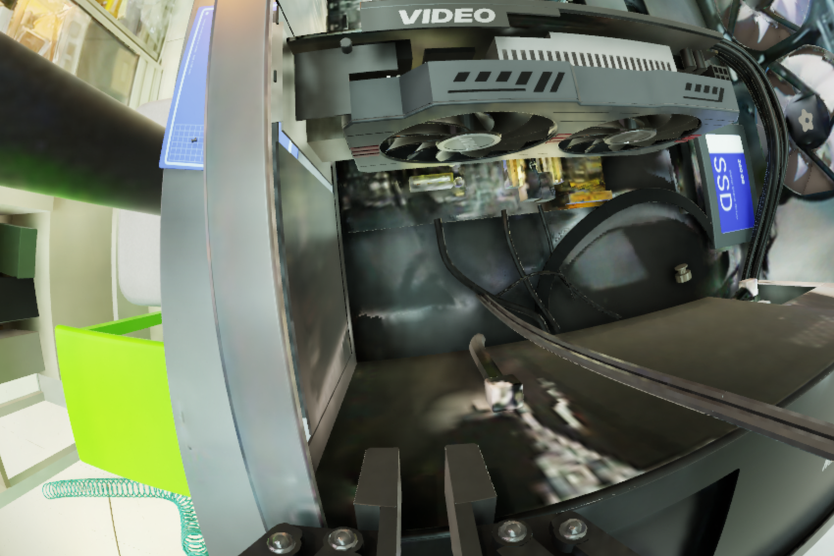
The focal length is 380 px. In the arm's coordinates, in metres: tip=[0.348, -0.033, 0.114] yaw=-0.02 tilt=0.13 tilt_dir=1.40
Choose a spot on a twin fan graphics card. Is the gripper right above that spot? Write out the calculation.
Twin fan graphics card: pixel (577, 81)
Going straight down, the gripper lands at: (407, 339)
Gap right in the image ≈ 0.057 m
Gap up in the image ≈ 0.111 m
Image right, in the arm's axes = (cos(yaw), sin(yaw)) = (cos(-0.02), sin(-0.02)) = (1.000, -0.020)
Image up, in the arm's axes = (-sin(yaw), cos(yaw)) = (0.020, 1.000)
Move = gap right · image right + gap up · image up = 0.057 · (1.000, -0.020) + 0.111 · (0.020, 1.000) = (0.059, 0.110) m
Goal = tip + move = (0.348, -0.033) + (0.059, 0.110) = (0.407, 0.077) m
Distance to move = √(0.059² + 0.110²) = 0.125 m
Lined up (within 0.02 m)? 0.125 ≥ 0.02, so no
